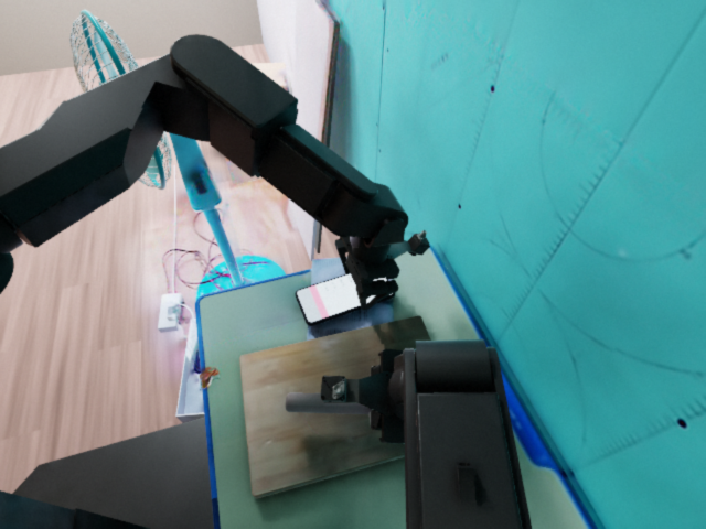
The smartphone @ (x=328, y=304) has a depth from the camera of 682 millimetres.
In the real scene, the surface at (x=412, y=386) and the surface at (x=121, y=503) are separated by 995 millimetres, point to point.
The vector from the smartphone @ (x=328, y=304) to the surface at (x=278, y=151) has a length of 273 millimetres.
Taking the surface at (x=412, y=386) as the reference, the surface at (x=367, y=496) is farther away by 204 millimetres.
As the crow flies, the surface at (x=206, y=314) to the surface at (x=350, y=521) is 389 millimetres.
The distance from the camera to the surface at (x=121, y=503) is 961 millimetres.
